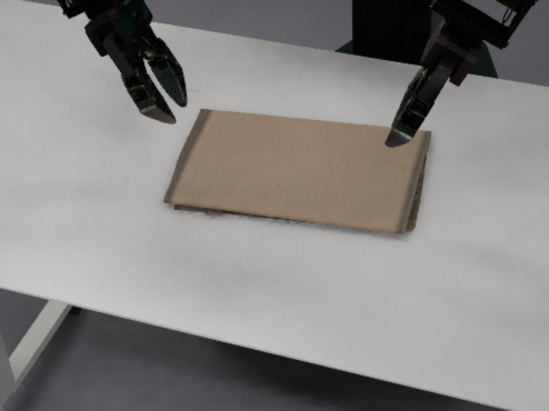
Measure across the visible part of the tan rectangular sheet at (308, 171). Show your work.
Actual size ≈ 34.6 cm
Edge pixels: (178, 159), (423, 183)
Size in the image = √((423 − 178)² + (183 − 159)²) = 246 px
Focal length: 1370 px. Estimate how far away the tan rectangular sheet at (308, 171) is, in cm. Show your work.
Depth = focal length × actual size / size in the image = 1370 × 34.6 / 246 = 192.7 cm
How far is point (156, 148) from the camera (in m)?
1.99
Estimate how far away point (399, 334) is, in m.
1.70
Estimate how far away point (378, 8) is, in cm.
249.5
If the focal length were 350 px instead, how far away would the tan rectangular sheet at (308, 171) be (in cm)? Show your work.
Depth = focal length × actual size / size in the image = 350 × 34.6 / 246 = 49.2 cm
